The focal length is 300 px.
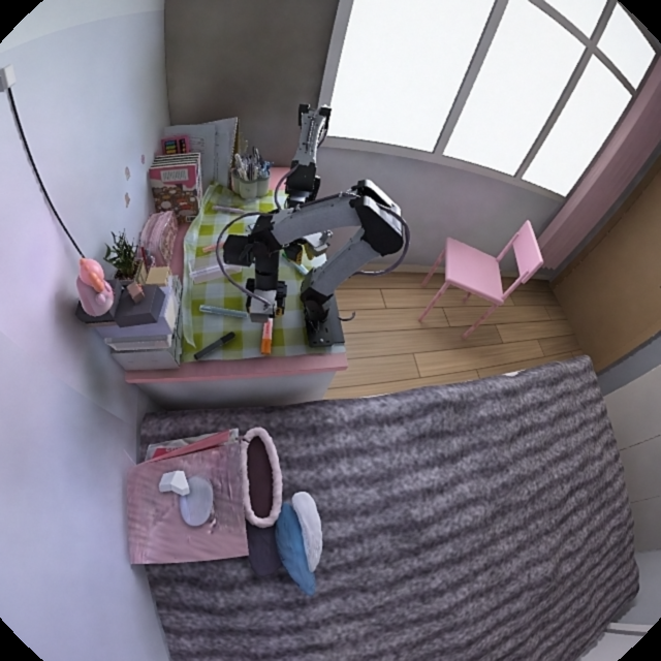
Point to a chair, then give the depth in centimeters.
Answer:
(460, 268), 154.5 centimeters

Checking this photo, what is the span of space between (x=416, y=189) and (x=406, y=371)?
1.01 metres

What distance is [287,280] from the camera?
90.1 cm

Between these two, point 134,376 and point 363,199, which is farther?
point 134,376

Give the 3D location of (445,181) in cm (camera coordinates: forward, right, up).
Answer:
(141.8, 62.5, 81.0)

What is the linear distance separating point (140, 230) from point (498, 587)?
5.223ft

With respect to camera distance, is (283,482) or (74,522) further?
(283,482)

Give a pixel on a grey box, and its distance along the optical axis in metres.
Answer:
(150, 305), 0.498 metres

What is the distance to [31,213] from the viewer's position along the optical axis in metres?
0.28

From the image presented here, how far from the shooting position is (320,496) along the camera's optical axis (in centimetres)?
69.7

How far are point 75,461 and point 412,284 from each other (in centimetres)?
203.1

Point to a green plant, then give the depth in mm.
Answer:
[137, 270], 622 mm

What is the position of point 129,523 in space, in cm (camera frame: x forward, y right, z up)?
(48.7, -46.4, -44.5)

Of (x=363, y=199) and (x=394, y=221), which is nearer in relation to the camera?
(x=363, y=199)

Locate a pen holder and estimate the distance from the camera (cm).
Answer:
(260,185), 103.5 cm

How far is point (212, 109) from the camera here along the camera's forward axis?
3.002ft

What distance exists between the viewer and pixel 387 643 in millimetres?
499

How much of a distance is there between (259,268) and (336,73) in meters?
0.89

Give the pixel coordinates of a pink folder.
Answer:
(140, 504)

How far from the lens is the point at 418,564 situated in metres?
0.64

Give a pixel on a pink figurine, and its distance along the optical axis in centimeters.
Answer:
(96,297), 41.1 centimeters

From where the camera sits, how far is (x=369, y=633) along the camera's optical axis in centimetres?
51.7

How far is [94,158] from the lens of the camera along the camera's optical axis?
440 millimetres
